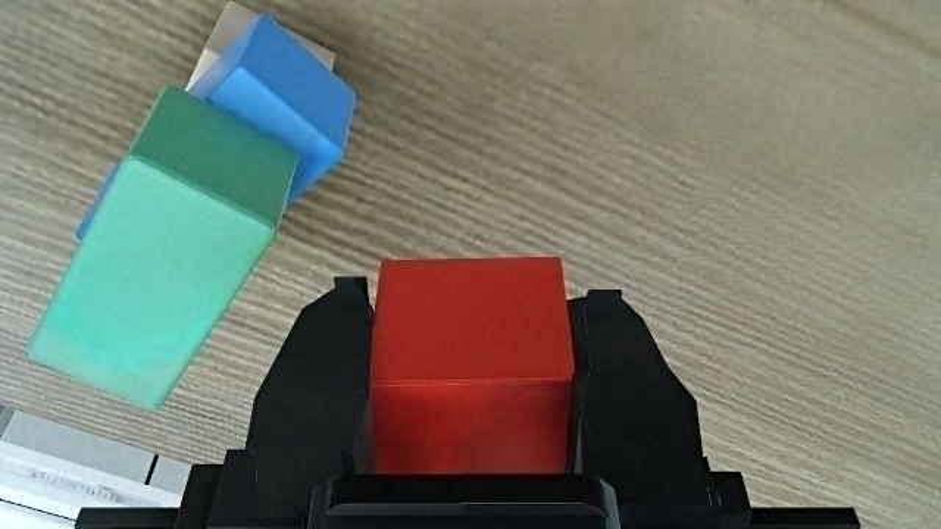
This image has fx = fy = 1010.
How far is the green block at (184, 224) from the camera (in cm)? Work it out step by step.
Physical size ~ 6.2 cm
Edge pixels: (100, 387), (239, 120)
Apparent size = sqrt((239 - 100)**2 + (387 - 120)**2) = 301 px
Depth = focal length * physical size / apparent size = 1010 * 6.2 / 301 = 20.8 cm
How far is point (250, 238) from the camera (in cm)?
18.7
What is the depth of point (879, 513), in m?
0.363
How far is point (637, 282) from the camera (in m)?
0.302
